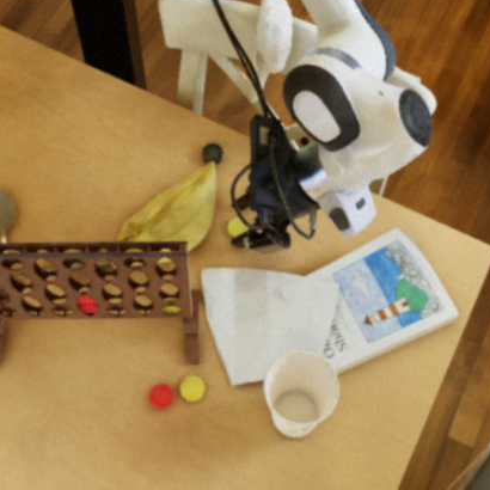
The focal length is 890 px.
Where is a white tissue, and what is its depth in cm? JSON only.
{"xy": [263, 316], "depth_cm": 119.4}
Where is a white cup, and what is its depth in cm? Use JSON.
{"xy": [293, 409], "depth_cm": 114.1}
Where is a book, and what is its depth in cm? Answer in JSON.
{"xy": [405, 292], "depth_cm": 120.6}
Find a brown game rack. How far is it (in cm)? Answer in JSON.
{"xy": [48, 308], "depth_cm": 113.2}
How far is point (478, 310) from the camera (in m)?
2.015
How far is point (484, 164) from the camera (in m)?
2.223
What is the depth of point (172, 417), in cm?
114.2
